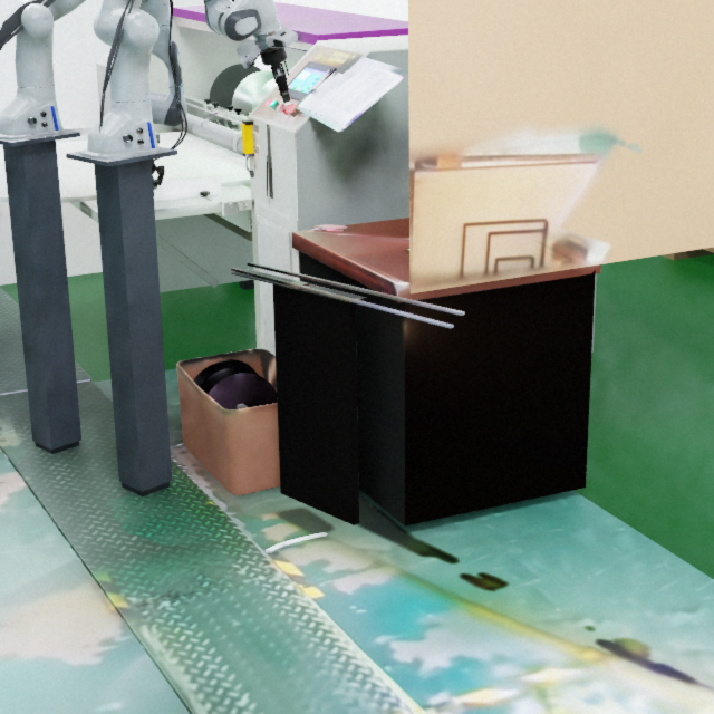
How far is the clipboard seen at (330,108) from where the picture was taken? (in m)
4.00

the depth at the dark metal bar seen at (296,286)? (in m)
3.76

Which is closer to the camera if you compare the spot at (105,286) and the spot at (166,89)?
spot at (105,286)

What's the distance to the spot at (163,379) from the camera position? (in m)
3.99

